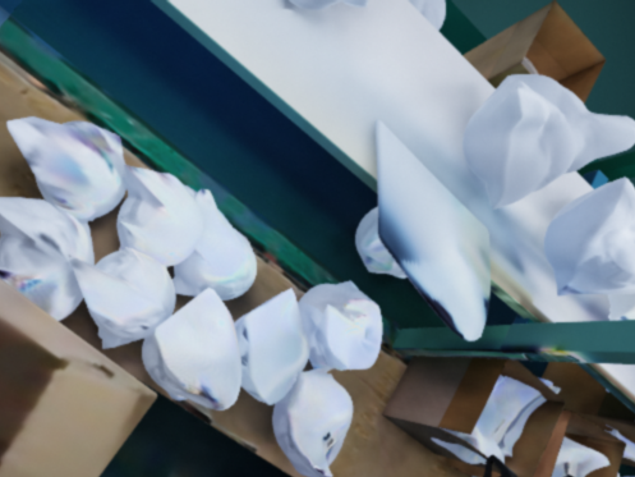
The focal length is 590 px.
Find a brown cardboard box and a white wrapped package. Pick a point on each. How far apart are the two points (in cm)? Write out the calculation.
Brown cardboard box: pixel (423, 380), depth ≈ 128.7 cm
White wrapped package: pixel (191, 338), depth ≈ 97.2 cm
Offset in the image plane ≈ 47.9 cm
Depth offset = 128.7 − 97.2 = 31.5 cm
Distance = √(offset in the image plane² + depth offset²) = √(47.9² + 31.5²) = 57.3 cm
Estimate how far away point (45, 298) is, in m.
0.94
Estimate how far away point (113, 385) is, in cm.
79.2
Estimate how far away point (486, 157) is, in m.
0.87
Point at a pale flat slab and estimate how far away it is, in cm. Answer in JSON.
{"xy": [454, 243], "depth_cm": 91.0}
